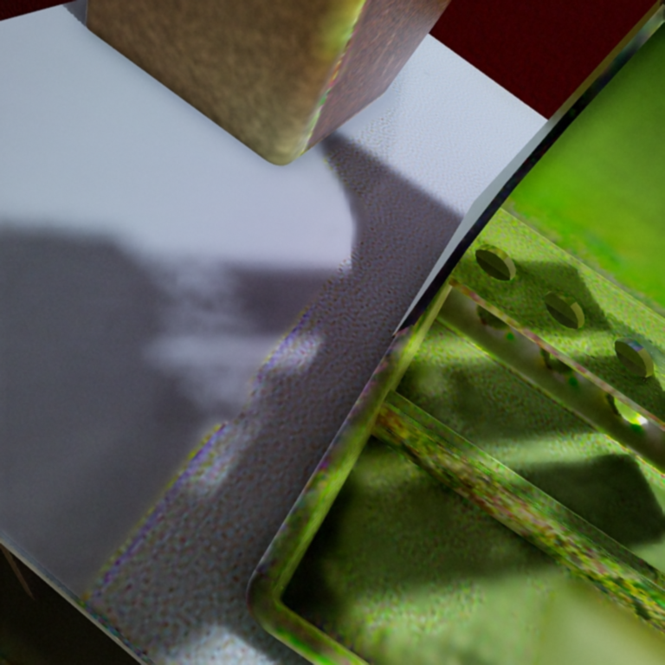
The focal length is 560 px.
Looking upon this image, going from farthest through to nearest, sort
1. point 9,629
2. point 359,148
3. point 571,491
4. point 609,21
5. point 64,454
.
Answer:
1. point 9,629
2. point 609,21
3. point 359,148
4. point 571,491
5. point 64,454

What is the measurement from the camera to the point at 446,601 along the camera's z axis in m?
0.155

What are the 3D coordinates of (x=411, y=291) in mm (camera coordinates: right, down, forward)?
(32, -16, 222)

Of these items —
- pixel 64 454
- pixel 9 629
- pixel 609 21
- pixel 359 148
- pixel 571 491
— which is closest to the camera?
pixel 64 454

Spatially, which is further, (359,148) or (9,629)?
(9,629)

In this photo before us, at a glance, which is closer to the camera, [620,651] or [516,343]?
[620,651]

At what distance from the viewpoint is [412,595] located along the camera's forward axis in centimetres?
15.2

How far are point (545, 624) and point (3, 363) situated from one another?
170mm

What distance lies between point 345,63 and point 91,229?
10.9cm

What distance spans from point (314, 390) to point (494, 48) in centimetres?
32.7

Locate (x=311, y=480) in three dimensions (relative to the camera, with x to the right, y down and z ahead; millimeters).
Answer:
(-5, 36, 135)

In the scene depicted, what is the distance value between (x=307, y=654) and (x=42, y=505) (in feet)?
0.245

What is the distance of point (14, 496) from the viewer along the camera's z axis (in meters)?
0.137

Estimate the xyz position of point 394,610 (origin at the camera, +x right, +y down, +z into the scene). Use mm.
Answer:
(16, 74, 149)

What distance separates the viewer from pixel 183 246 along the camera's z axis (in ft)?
0.642

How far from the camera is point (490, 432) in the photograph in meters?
0.191

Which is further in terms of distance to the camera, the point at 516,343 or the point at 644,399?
the point at 516,343

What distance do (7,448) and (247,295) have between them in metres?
0.085

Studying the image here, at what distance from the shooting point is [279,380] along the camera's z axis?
7.10 inches

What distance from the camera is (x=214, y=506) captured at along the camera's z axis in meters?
0.152

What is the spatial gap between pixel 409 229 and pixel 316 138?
5.6cm

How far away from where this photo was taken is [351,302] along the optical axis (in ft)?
0.684

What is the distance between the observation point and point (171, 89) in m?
0.236
